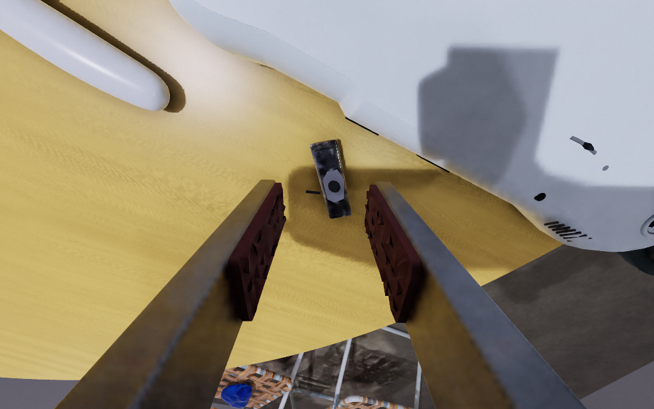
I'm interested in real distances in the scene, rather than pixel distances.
1. Can you estimate how far pixel (505, 238) is from pixel (393, 352)? Roughly is fine.
Approximately 171 cm.
2. Can you estimate how far pixel (329, 107) is from pixel (462, 181)? Roughly is fine.
Approximately 7 cm.
3. Can you estimate how far pixel (219, 200) is from pixel (238, 143)? Roughly is fine.
Approximately 3 cm.
4. camera to pixel (462, 181) distance pls
Roughly is fine.
Approximately 10 cm.
5. Tell me the distance between the camera and pixel (238, 143). Roughly is fine.
Approximately 9 cm.
